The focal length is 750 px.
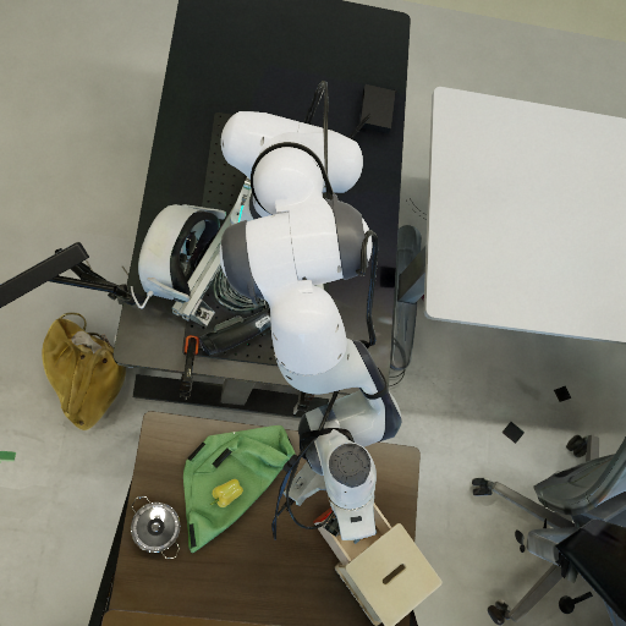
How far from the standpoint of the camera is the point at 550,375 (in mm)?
2591

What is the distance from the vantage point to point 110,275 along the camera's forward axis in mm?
2435

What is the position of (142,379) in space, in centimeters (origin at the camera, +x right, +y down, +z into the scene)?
(-53.0, 20.7, 233.2)

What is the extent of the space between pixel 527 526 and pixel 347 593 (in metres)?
1.031

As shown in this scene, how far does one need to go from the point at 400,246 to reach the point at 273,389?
66.6cm

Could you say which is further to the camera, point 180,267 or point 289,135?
point 180,267

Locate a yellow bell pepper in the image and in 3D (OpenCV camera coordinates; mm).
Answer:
[234,492], at (-166, 377, 1582)

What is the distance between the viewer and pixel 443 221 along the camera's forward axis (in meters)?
1.881

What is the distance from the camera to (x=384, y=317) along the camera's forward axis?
1.723m

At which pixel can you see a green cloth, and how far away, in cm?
(201, 475), 161.8 cm

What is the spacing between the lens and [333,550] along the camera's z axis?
1614 mm

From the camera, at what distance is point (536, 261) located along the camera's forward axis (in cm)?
189.3

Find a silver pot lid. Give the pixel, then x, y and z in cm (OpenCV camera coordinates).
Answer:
[153, 519], at (-32.9, 42.5, 155.0)

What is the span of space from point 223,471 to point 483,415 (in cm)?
116.7

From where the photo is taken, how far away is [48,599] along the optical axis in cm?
213.4

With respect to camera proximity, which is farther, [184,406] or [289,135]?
[184,406]

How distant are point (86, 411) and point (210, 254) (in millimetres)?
833

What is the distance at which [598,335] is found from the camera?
1.862m

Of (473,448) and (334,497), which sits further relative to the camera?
(473,448)

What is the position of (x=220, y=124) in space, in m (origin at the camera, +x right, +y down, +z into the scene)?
(-0.219, -0.449, 1.785)
